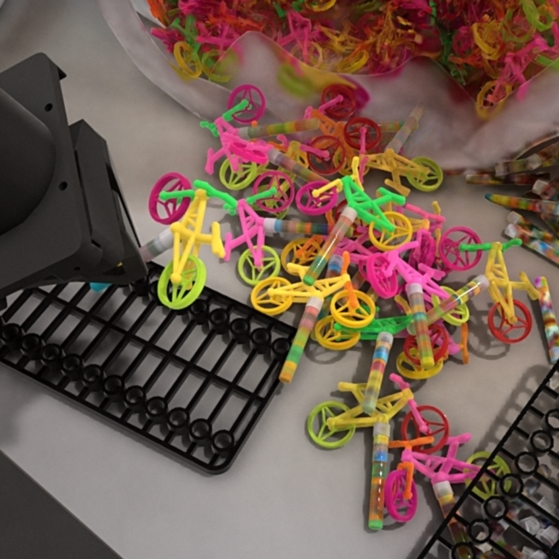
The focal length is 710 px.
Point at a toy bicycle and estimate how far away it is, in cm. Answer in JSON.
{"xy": [308, 150], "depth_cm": 50.4}
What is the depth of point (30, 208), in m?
0.275
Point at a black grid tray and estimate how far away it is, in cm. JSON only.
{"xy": [117, 395], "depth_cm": 41.5}
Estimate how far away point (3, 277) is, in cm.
27.1
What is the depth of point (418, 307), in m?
0.423
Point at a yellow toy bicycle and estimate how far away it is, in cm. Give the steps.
Pixel: (175, 233)
Edges: (167, 306), (198, 180)
Apparent span = sqrt((198 - 167)**2 + (306 - 180)**2) = 130 px
Real span ~ 6.3 cm
Depth = focal length * real span / apparent span = 710 * 6.3 / 130 = 34.4 cm
